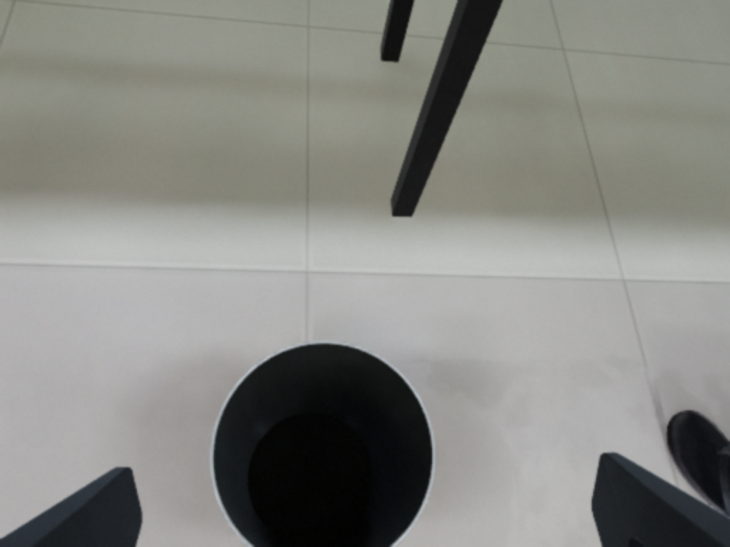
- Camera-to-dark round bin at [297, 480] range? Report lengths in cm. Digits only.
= 83.7
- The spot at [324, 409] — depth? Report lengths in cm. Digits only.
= 86.7
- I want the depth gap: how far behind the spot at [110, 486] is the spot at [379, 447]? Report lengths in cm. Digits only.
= 71.2
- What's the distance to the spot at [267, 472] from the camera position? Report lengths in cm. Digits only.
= 83.6
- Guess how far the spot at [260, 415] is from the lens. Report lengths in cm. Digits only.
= 77.0
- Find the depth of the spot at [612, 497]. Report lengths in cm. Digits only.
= 9.9
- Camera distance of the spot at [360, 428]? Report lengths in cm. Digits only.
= 85.5
